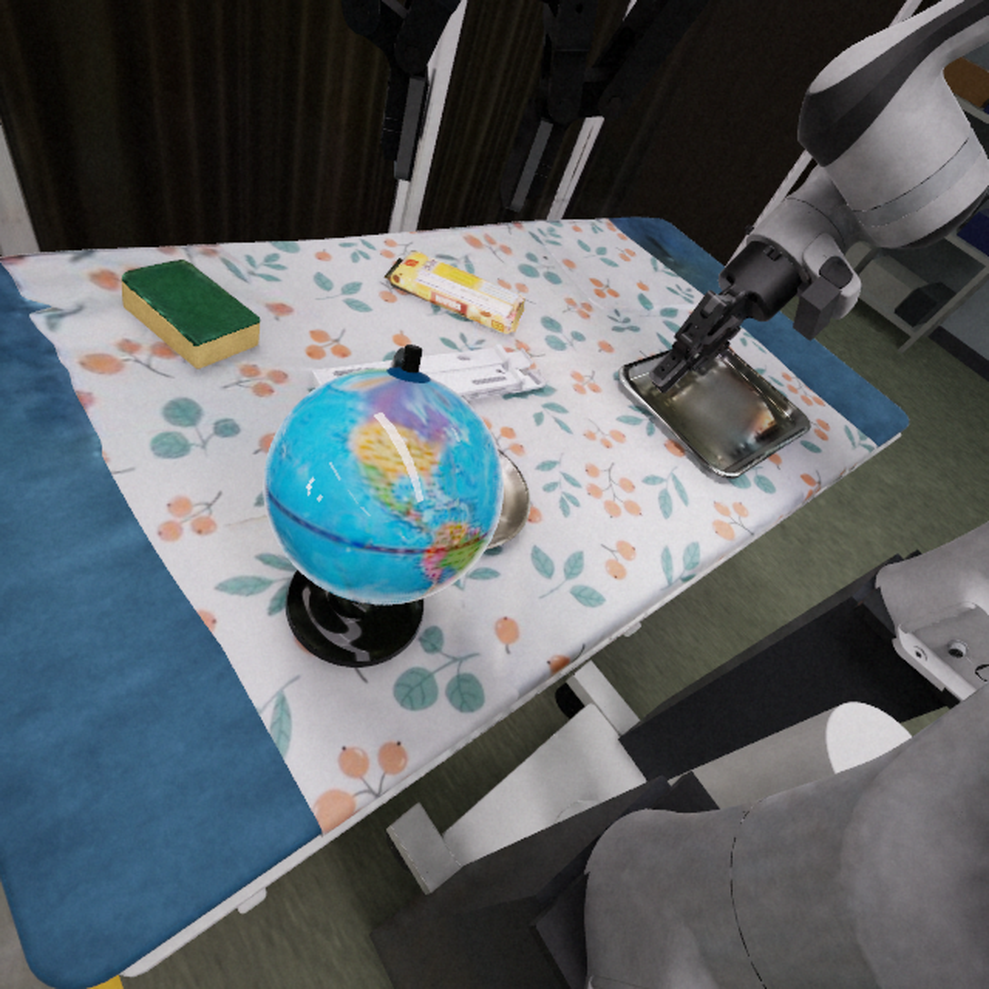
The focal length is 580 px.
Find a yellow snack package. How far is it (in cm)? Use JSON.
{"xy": [490, 309], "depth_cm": 74.3}
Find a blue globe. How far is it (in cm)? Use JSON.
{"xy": [380, 541], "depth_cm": 29.2}
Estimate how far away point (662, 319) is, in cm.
92.5
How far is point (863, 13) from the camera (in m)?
1.127
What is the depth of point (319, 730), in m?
0.403
